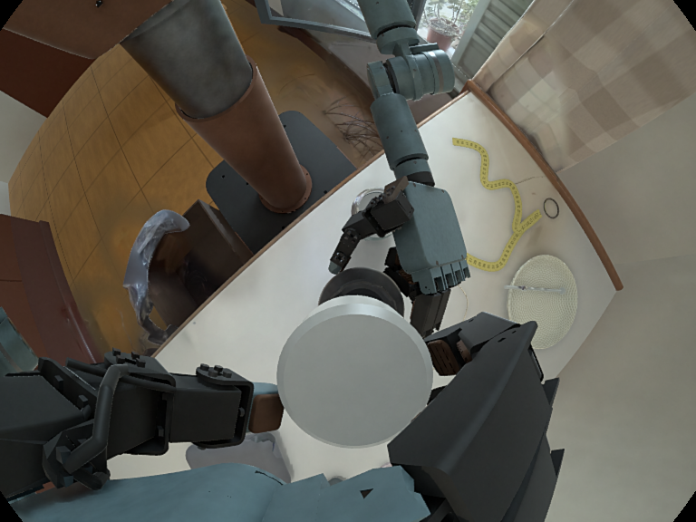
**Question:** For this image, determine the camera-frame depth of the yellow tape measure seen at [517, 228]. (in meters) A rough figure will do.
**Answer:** 0.50m.

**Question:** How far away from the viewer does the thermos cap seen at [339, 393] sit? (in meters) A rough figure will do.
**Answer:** 0.11m.

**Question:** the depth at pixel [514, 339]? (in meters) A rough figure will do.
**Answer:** 0.06m.

